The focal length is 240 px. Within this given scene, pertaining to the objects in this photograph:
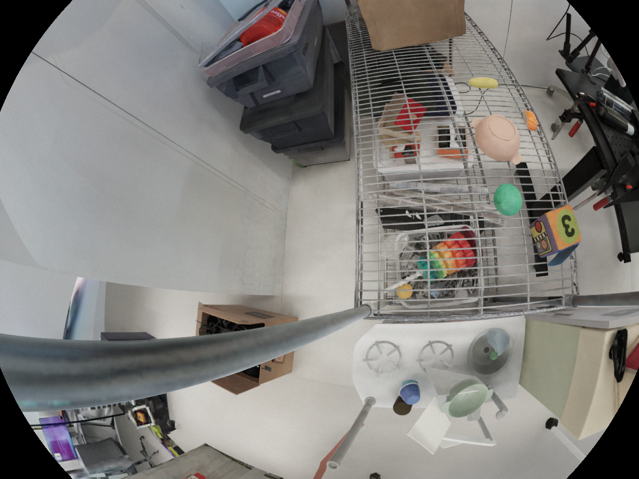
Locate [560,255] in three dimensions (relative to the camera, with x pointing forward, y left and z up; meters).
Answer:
(0.305, -0.495, -0.033)

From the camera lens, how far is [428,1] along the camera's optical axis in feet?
1.372

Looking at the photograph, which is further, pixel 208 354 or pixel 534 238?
pixel 534 238

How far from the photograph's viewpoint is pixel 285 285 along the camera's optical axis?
1360mm

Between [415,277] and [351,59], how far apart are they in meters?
0.824

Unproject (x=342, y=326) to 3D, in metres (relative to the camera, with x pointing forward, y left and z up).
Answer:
(0.268, -0.027, -0.103)

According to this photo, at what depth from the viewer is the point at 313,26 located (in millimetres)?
715

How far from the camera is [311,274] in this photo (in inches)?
51.80

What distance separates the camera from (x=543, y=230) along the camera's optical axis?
1.037 ft

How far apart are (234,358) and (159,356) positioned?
40mm

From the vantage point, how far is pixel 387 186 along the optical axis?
49.80 inches

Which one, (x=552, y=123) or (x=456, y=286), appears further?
(x=552, y=123)

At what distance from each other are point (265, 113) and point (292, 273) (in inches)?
34.35

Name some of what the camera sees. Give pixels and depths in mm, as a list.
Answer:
- pot [499, 133]: 381 mm
- colourful cloth cube [561, 240]: 275 mm

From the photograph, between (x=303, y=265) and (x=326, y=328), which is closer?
(x=326, y=328)

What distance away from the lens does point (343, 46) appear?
105.2 cm

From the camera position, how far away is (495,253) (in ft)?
2.826

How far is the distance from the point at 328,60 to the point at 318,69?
219 millimetres
